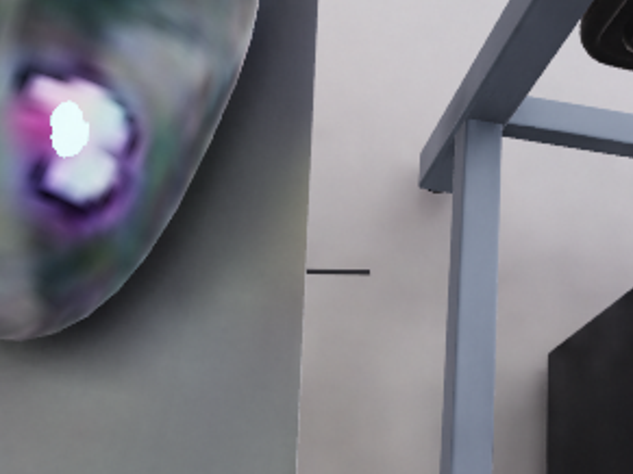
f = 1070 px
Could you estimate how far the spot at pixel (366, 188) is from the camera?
The distance between the lens and the spot at pixel (366, 188) is 127.9 cm.
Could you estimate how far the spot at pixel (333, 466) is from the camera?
The distance between the lens and the spot at pixel (333, 466) is 113.6 cm.
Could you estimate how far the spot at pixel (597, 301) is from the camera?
The distance between the lens and the spot at pixel (597, 301) is 127.5 cm.
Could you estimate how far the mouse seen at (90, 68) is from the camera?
The distance between the lens and the mouse seen at (90, 68) is 20.6 cm.
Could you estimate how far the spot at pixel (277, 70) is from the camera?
The distance between the lens and the spot at pixel (277, 70) is 25.7 cm.
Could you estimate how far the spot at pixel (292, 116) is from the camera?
The distance between the lens and the spot at pixel (292, 116) is 25.3 cm.
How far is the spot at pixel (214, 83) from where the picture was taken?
The spot at pixel (214, 83) has a depth from the camera of 22.8 cm.
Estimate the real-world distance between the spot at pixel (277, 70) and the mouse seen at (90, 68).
The 3D distance between the spot at pixel (277, 70) and the mouse seen at (90, 68) comes to 6.2 cm.
